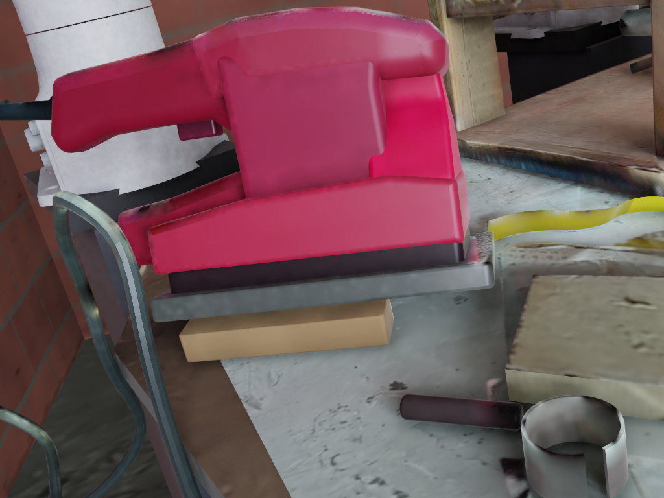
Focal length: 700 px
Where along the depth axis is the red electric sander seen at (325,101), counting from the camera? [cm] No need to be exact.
32
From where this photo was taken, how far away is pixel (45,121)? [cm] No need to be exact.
60
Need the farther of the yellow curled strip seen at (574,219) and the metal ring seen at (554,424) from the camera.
yellow curled strip
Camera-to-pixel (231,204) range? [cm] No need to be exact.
33
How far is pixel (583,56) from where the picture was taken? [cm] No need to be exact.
86
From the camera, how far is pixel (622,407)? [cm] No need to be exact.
24
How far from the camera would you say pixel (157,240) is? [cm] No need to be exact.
34
